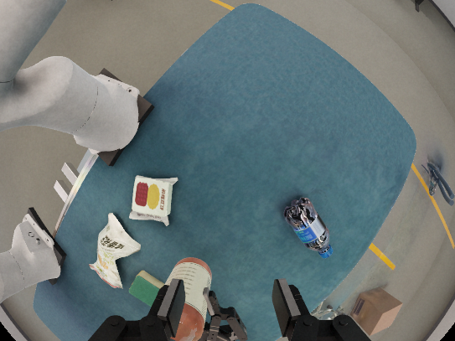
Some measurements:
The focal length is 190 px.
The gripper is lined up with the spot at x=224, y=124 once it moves 0.01m left and 0.14m up.
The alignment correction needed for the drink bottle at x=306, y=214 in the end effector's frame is 0.14m right and 0.03m down.
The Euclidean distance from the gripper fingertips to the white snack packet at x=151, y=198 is 0.30m.
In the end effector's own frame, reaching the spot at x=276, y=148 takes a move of 0.10m right, 0.09m up and 0.30m forward.
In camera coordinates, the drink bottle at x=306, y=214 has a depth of 0.33m.
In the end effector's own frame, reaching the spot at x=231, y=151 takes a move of 0.01m right, 0.08m up and 0.30m forward.
